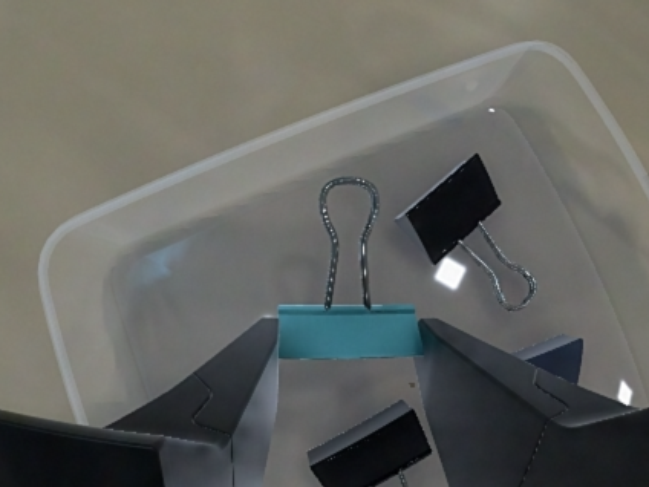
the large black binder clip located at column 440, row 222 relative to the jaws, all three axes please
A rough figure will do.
right by 0.03 m, up by 0.02 m, forward by 0.04 m
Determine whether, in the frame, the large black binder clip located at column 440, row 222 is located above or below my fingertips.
above
